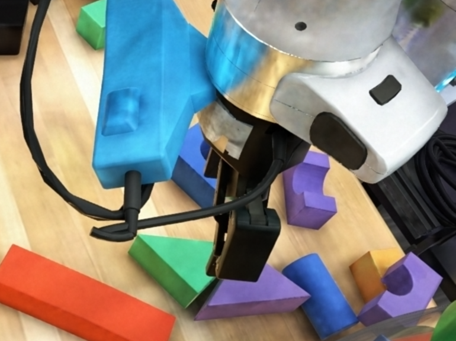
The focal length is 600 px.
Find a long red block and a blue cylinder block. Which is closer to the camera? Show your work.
Long red block: at (107, 328), depth ~ 48.2 cm
Blue cylinder block: at (323, 311), depth ~ 55.7 cm
Depths: 48.2 < 55.7
Closer: long red block
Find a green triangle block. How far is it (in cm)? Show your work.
Location: (186, 263)
Opposite edges: (159, 235), (208, 285)
Size in pixels = sqrt((208 - 159)**2 + (285 - 235)**2) = 70 px
Actual size ~ 6.2 cm
Depth = focal length * actual size / size in pixels = 600 * 6.2 / 70 = 53.1 cm
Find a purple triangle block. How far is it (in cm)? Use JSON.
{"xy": [227, 299], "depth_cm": 52.7}
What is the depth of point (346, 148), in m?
0.296
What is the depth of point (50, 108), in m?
0.635
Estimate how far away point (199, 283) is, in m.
0.528
